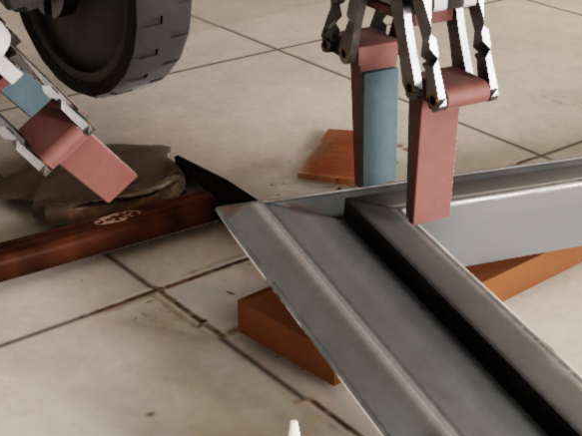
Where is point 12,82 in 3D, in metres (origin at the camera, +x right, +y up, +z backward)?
(-0.124, 0.061, -0.522)

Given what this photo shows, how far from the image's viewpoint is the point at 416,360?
458 millimetres

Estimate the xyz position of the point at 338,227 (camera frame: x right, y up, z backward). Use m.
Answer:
(0.024, -0.005, -0.562)

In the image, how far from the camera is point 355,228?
55.7 centimetres

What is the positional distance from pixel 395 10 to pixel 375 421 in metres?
0.177

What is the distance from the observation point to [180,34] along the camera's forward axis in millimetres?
780

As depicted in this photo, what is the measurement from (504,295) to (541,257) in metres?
0.031

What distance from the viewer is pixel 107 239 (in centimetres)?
64.3

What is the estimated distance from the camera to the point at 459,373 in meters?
0.451

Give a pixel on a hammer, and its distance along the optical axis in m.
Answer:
[78,245], 0.634 m

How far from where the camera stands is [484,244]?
1.914 feet

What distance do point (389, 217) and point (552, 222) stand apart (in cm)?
10.1

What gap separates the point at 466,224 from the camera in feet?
1.881

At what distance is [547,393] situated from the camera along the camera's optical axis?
0.419m
